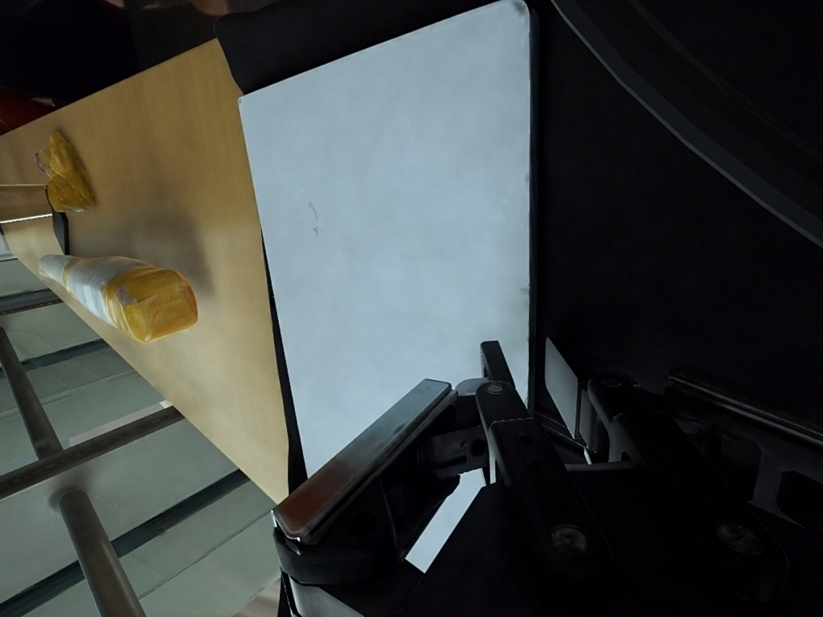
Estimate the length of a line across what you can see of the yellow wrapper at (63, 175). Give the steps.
Actual size ≈ 13.0 cm
Opposite edges: (50, 137), (76, 212)
Apparent size = √((76 − 50)² + (212 − 137)²) = 79 px
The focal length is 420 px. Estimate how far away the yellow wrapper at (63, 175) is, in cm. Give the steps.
Distance = focal length × actual size ÷ apparent size = 420 × 13.0 ÷ 79 = 69.1 cm
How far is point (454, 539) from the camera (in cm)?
7.9
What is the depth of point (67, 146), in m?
0.663
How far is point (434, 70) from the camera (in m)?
0.165
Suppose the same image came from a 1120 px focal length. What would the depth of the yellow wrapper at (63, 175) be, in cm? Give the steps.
Distance = focal length × actual size ÷ apparent size = 1120 × 13.0 ÷ 79 = 184.3 cm
